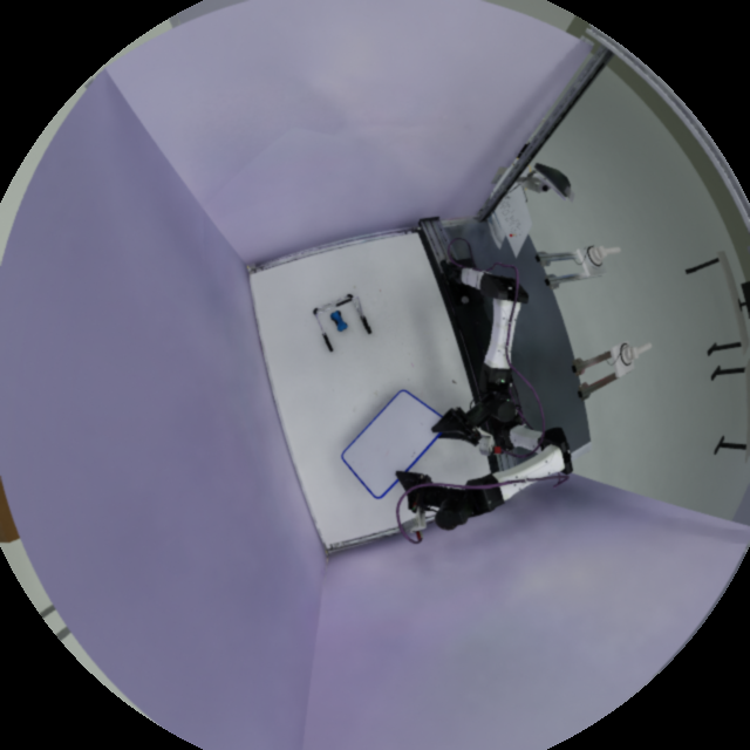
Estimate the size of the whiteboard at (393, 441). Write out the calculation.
Physical size ~ 30.0 cm
Opposite edges: (358, 479), (427, 405)
Apparent size = sqrt((427 - 358)**2 + (479 - 405)**2) = 101 px
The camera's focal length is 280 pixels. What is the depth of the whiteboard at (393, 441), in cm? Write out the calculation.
Depth = focal length * physical size / apparent size = 280 * 30.0 / 101 = 83.2 cm
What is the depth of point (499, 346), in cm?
68.0
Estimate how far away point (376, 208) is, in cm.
92.1
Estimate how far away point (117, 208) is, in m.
0.252
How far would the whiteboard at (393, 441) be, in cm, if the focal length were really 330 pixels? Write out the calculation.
Depth = focal length * physical size / apparent size = 330 * 30.0 / 101 = 98.0 cm
